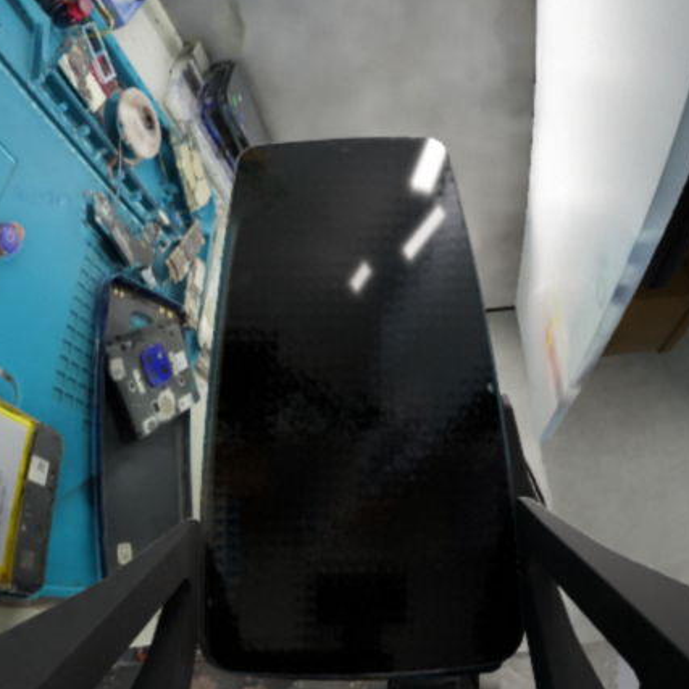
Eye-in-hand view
Looking at this photo, what's the depth of the black screen at [384, 347]? No need to be exact. Tell me briefly.
Looks like 13 cm.

Looking at this photo, what's the depth of the blue fingerprint sensor at [7, 244]? No need to be exact. Tell me briefly.
Looks like 17 cm.

Looking at this photo, what's the depth of the spot at pixel [407, 525]? No need to be exact. Tell me briefly.
Looks like 11 cm.

